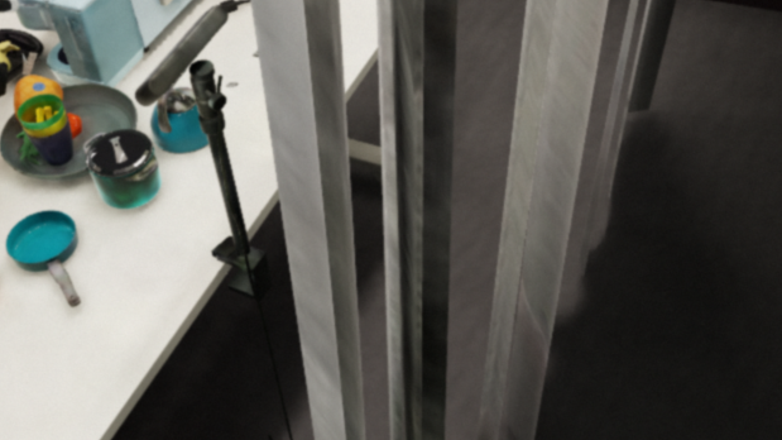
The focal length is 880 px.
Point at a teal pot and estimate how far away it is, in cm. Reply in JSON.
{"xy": [114, 191], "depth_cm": 145.0}
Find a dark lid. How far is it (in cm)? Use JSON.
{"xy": [119, 147], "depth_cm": 144.6}
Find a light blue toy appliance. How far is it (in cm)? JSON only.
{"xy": [132, 8], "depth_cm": 168.9}
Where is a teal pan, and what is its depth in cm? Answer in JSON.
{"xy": [47, 249], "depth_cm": 144.0}
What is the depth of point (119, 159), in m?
1.437
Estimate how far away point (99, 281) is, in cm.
138.7
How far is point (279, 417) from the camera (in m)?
2.052
